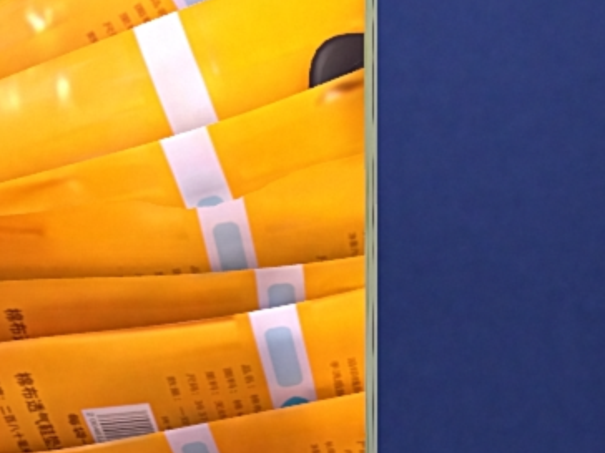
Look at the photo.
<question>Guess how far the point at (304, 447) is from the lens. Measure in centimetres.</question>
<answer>40.8 cm or so.</answer>
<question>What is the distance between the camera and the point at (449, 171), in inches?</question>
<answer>2.9 in.</answer>
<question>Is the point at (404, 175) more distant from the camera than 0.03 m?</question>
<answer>yes</answer>
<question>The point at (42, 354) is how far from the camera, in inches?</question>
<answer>Somewhere near 15.3 in.</answer>
